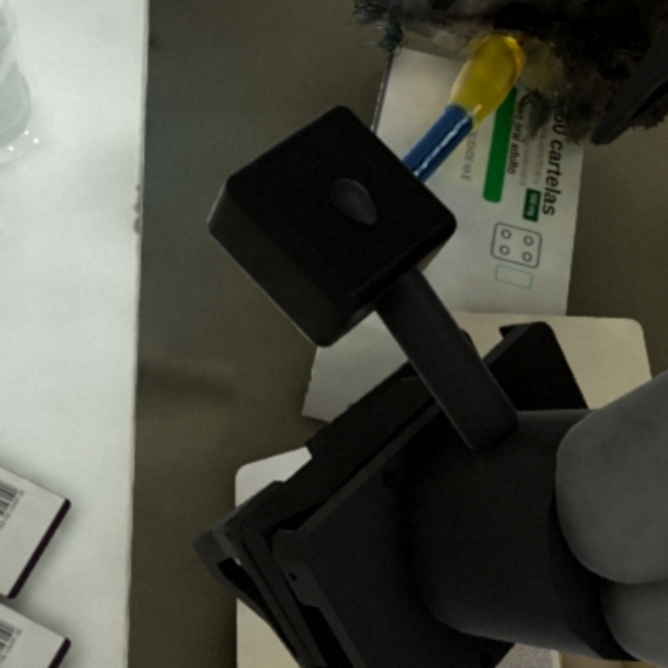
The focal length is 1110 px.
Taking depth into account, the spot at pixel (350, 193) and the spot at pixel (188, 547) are 32.4 centimeters apart.
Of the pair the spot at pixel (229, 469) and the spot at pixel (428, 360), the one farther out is the spot at pixel (229, 469).
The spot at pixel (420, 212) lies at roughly 25.7 centimeters from the camera.
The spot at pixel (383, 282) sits 24.6 centimeters from the camera.
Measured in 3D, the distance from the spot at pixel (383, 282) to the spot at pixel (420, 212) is 2.2 centimeters.
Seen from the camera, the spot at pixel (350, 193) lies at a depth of 25.1 centimeters.
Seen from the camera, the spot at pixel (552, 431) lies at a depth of 24.9 centimeters.
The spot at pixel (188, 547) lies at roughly 53.5 centimeters from the camera.
